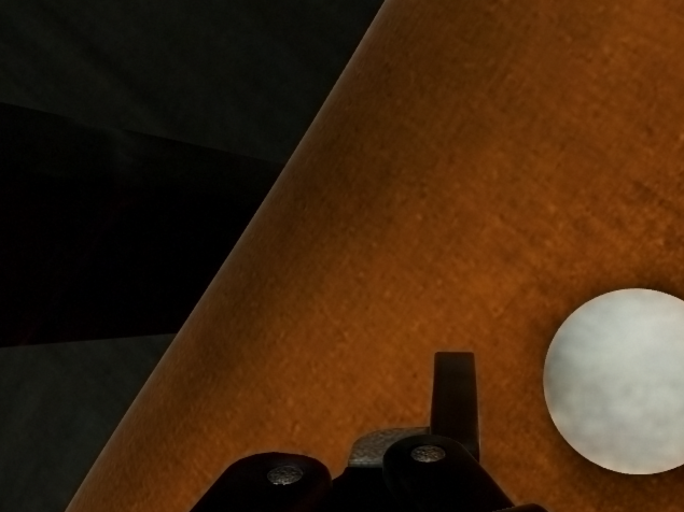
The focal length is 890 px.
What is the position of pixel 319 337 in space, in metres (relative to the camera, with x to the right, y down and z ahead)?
(-0.006, 0.022, 0.241)

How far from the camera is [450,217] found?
22.2 centimetres

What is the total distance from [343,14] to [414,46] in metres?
0.526

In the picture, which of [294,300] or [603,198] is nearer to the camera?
[603,198]

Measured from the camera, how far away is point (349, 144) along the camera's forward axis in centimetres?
25.1

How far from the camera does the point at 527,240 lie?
0.209 meters

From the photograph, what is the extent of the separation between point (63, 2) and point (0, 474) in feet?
1.535

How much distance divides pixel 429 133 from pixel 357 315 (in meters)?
0.051

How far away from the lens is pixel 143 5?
2.779 feet

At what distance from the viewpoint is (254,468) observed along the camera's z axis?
115mm

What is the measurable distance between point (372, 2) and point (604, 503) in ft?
1.977

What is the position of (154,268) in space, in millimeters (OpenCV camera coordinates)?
(-78, 5, 384)

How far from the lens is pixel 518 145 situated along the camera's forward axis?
8.39 inches

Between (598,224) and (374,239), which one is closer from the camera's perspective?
(598,224)

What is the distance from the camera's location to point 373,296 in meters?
0.232

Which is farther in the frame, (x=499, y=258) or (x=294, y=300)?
(x=294, y=300)

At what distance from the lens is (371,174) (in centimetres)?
24.0
